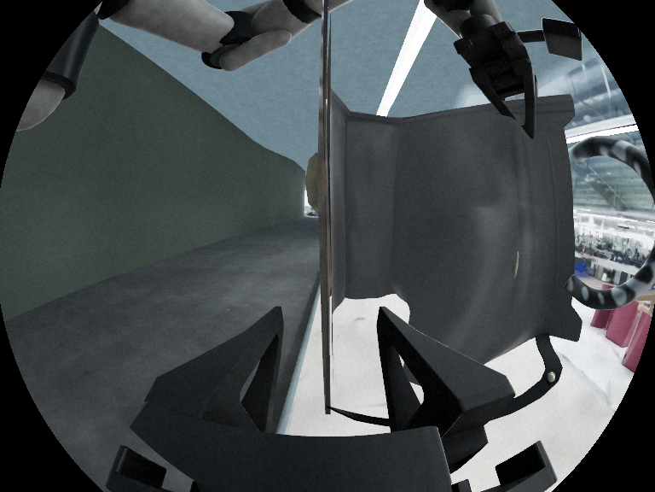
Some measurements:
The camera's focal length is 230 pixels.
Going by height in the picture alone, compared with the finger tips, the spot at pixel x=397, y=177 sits higher.
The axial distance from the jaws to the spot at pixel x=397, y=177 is 5.6 inches.
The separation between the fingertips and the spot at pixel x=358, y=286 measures 4.5 inches.
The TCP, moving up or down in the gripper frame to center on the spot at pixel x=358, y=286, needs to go 2.0 inches down.
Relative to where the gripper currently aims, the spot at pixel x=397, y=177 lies 2.8 inches right and 2.1 inches up.
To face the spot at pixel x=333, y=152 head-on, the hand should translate 0.1 inches right and 3.0 inches up.
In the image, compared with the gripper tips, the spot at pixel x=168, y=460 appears lower.
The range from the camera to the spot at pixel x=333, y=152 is 7.7 inches.
